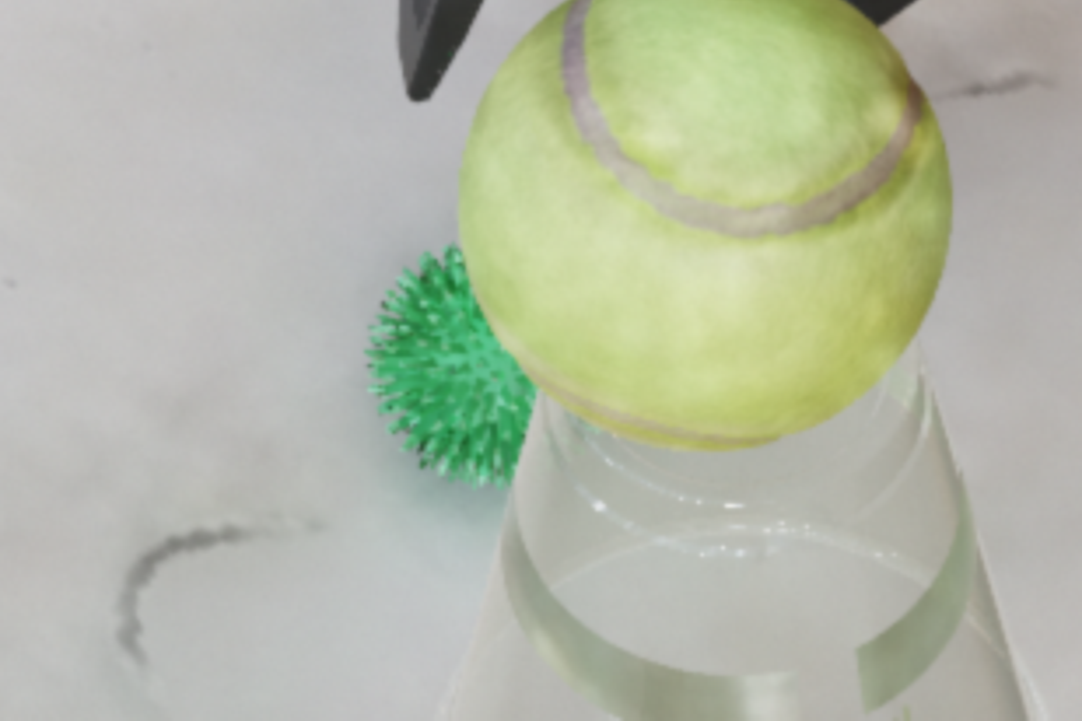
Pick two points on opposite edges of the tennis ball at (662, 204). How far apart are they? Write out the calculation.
True size ≈ 6.3 cm
Endpoints: (459, 204), (951, 204)
Size in the image = 951 − 459 = 492 px
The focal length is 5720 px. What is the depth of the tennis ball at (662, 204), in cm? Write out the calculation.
Distance from the camera = focal length × true size ÷ size in the image = 5720 × 6.3 ÷ 492 = 73.2 cm
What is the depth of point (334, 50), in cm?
94.6
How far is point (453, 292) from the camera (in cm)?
87.7
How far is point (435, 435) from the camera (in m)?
0.872
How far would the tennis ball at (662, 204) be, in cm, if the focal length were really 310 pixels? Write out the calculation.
Distance from the camera = focal length × true size ÷ size in the image = 310 × 6.3 ÷ 492 = 4.0 cm
